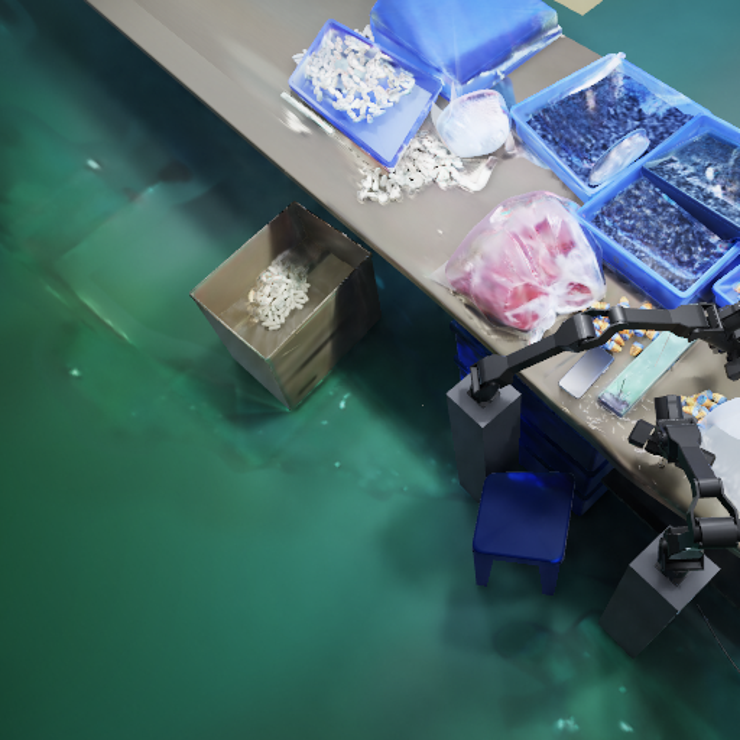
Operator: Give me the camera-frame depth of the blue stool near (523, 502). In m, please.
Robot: 2.16 m
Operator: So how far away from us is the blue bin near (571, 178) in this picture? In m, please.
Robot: 2.19 m
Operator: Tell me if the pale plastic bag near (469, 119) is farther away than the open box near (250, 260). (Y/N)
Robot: N
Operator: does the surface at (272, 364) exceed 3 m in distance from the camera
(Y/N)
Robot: N
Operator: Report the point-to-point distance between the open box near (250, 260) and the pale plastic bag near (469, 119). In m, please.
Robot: 0.94 m
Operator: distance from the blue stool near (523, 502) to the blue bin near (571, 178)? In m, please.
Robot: 0.94 m
